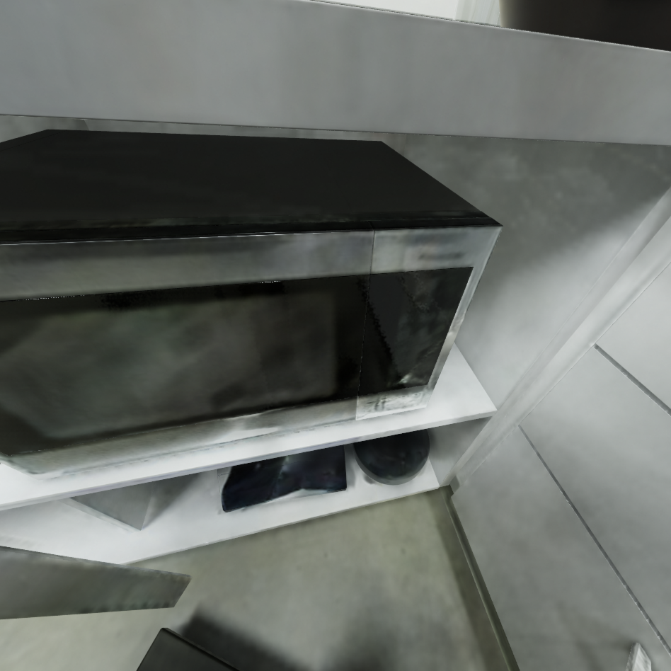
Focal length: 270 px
> which one is more distant the spot at <369, 464> or the drawer at <553, 631>
The spot at <369, 464>.
> What's the camera's distance to the microwave at <68, 309>? Give it in cm.
22.3 cm.
> What's the length of the vector from the microwave at <68, 309> to the spot at <162, 592>? Give it in cm.
20.7 cm.
> What is the direct line distance between the spot at <308, 560> and the drawer at <553, 631>? Give it in cm.
51.8 cm.
